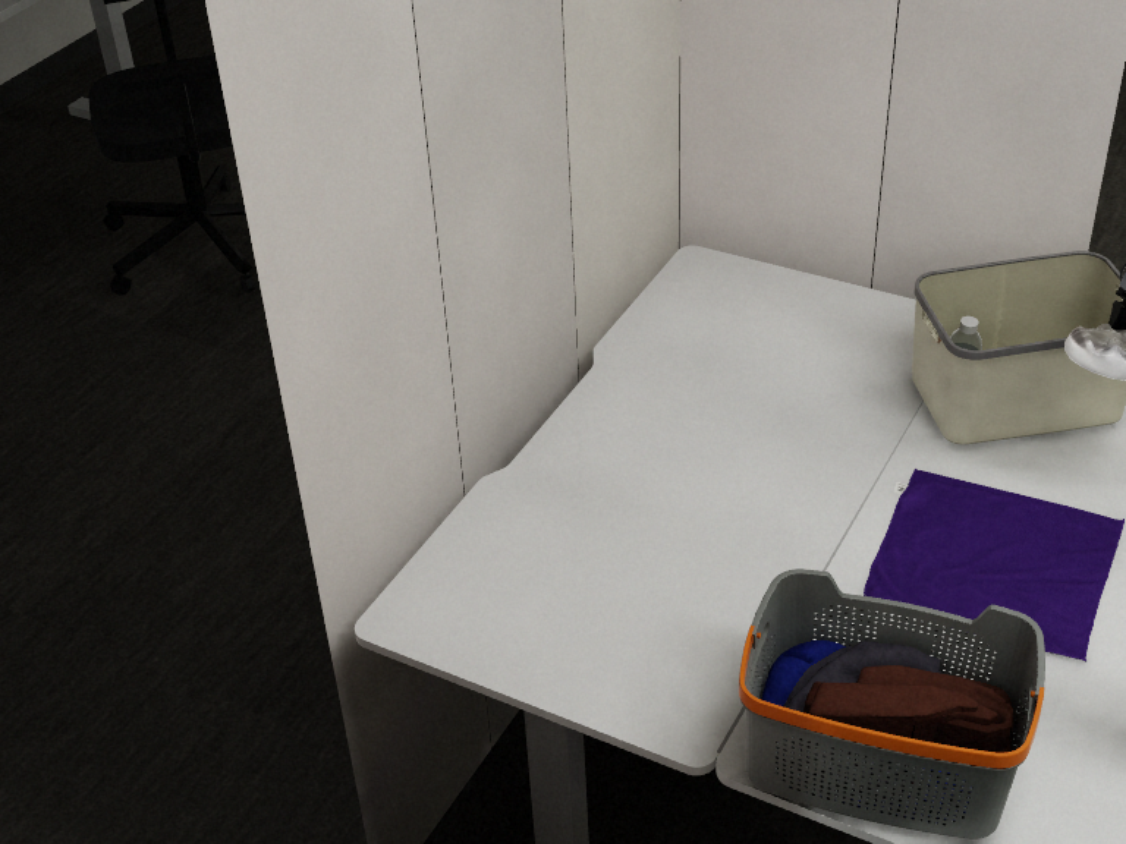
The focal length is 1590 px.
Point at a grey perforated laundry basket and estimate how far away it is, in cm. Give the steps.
Location: (820, 592)
Endpoints: (739, 675), (1034, 733)
Size in the image = √((1034 − 739)² + (733 − 675)²) = 301 px
True size ≈ 38.3 cm
Distance = focal length × true size / size in the image = 1590 × 38.3 / 301 = 202.3 cm
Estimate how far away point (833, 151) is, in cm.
297.7
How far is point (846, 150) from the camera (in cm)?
296.5
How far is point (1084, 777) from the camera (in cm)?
213.7
